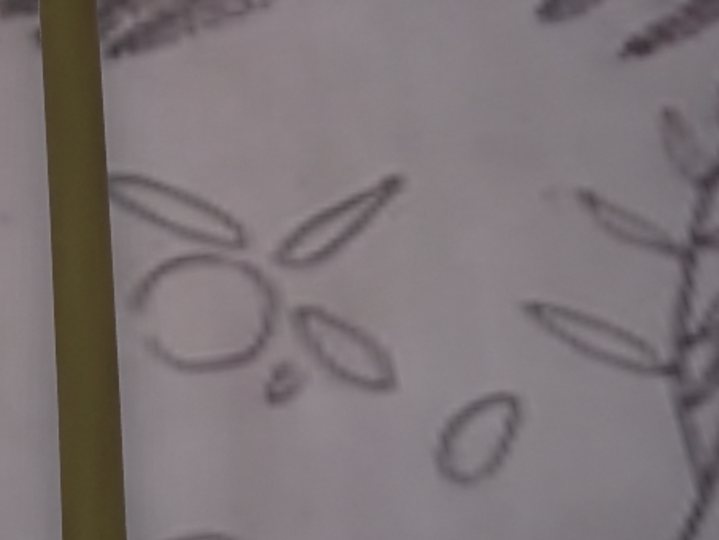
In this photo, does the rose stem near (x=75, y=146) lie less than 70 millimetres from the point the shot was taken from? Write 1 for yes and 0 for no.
0
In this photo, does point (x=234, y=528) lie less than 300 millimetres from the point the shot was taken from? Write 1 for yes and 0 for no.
1
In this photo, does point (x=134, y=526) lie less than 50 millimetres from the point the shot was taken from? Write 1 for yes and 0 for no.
0
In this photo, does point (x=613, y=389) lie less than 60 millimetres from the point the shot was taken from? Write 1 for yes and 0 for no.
0
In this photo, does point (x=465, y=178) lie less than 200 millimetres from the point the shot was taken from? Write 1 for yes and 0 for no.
1
